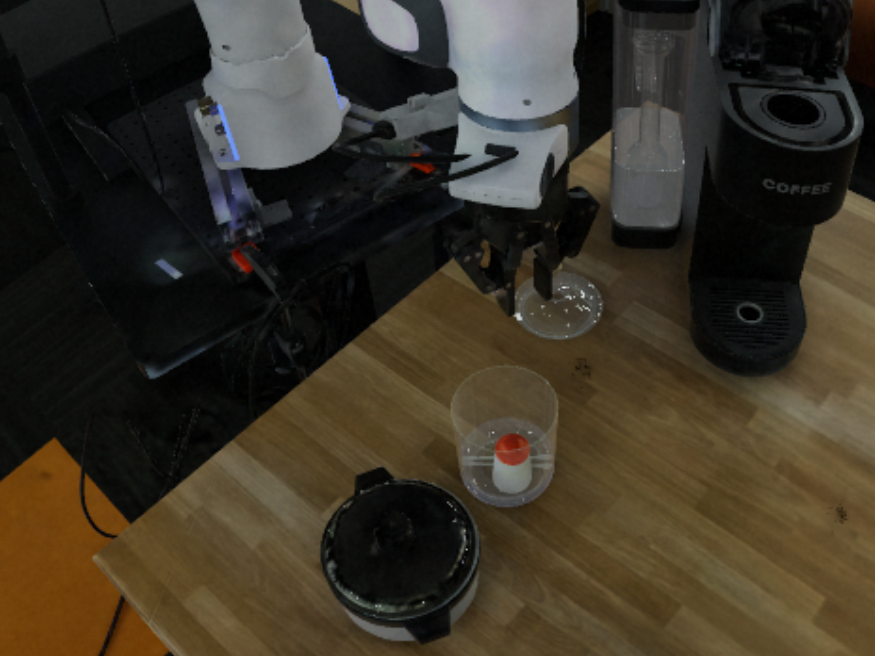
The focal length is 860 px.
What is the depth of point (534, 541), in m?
0.717
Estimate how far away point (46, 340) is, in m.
2.078
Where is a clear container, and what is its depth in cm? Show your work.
Location: (506, 387)
Endpoints: (504, 365), (504, 507)
Apparent size = 507 - 365 = 142 px
Physical size: about 12.2 cm
Distance from the camera = focal length * physical size / apparent size = 860 * 12.2 / 142 = 73.9 cm
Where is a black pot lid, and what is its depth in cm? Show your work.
Location: (372, 538)
Endpoints: (320, 548), (474, 548)
Apparent size = 474 - 320 = 154 px
Physical size: about 12.1 cm
Distance from the camera = focal length * physical size / apparent size = 860 * 12.1 / 154 = 67.6 cm
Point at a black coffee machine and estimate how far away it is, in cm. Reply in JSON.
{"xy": [796, 40], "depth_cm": 61.0}
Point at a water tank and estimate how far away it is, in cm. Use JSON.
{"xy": [664, 97], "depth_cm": 75.8}
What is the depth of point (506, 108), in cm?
56.2
